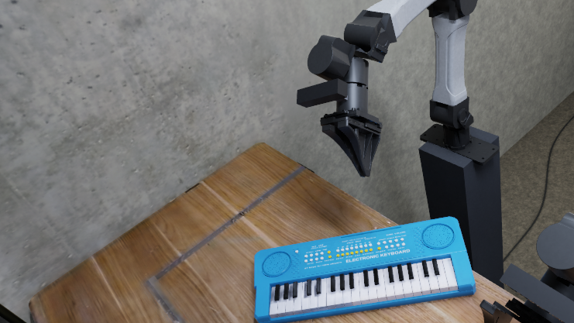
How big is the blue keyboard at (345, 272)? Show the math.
True span ≈ 42.6 cm
Edges: (254, 287), (467, 254)
Span in pixels = √((467 − 254)² + (287 − 254)²) = 216 px
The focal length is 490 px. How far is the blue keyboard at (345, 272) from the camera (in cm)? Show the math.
Depth = focal length × true span / span in pixels = 490 × 42.6 / 216 = 96.6 cm
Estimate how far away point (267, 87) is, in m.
1.42
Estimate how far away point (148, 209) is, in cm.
132.5
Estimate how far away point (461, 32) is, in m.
1.03
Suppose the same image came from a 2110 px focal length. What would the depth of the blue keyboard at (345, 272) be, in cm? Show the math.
Depth = focal length × true span / span in pixels = 2110 × 42.6 / 216 = 416.1 cm
